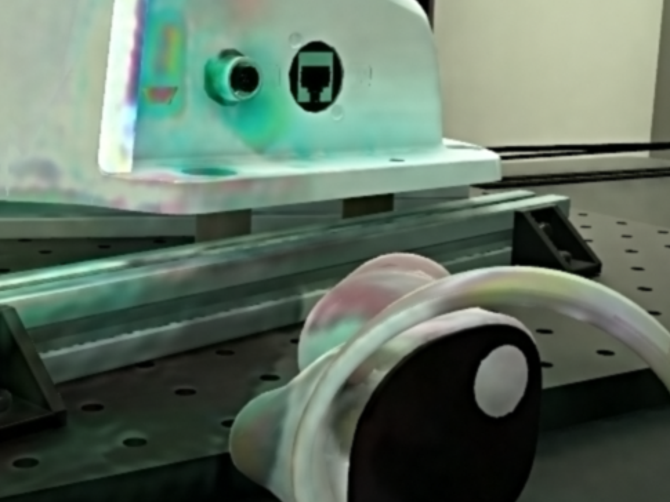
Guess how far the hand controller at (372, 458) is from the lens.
It's about 20.1 cm away.

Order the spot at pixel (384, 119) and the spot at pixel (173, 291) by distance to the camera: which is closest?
The nearer one is the spot at pixel (173, 291).

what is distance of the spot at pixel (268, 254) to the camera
Looks like 33.4 cm.

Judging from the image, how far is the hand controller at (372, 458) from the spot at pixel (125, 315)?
About 12.5 cm.

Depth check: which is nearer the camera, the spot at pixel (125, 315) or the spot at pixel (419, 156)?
That would be the spot at pixel (125, 315).

